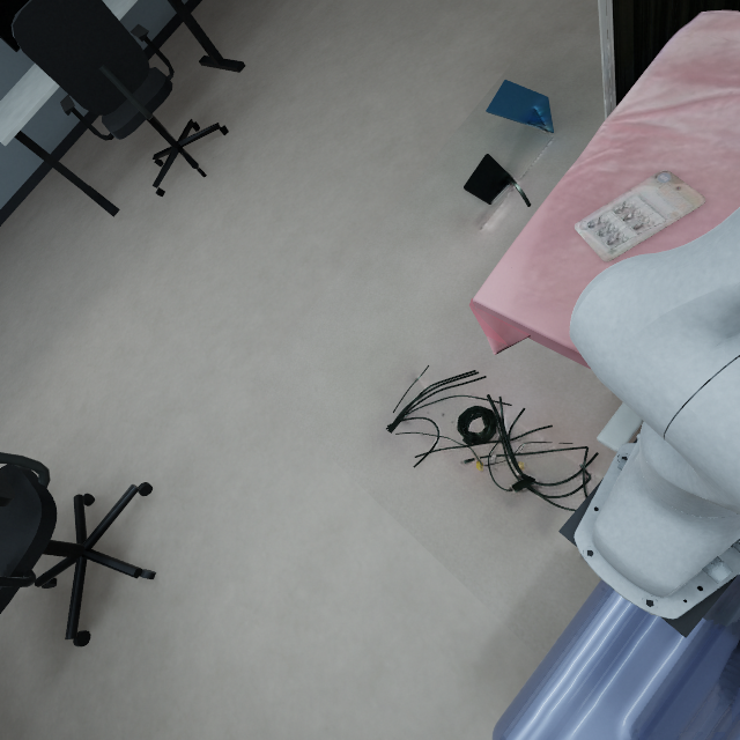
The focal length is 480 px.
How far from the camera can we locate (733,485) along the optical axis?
30.7cm

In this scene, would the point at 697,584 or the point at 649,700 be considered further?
the point at 649,700

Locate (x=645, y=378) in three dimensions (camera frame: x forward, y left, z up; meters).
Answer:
(0.340, -0.194, -0.006)

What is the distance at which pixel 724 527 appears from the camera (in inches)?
19.25

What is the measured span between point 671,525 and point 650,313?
12.00 inches

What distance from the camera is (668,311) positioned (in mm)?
312

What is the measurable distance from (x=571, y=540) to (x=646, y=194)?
58.6 cm

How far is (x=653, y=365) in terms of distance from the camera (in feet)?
1.091

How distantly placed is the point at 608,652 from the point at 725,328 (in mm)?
790

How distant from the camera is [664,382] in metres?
0.329

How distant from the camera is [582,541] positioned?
63.0 cm

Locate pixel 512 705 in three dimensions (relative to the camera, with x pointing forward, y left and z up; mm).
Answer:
(908, -268, -631)

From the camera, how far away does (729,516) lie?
0.467m

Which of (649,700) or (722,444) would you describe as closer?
(722,444)

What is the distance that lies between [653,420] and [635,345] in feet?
0.188

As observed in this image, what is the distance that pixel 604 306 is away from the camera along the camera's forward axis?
0.365 meters

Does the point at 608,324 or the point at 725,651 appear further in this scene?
the point at 725,651
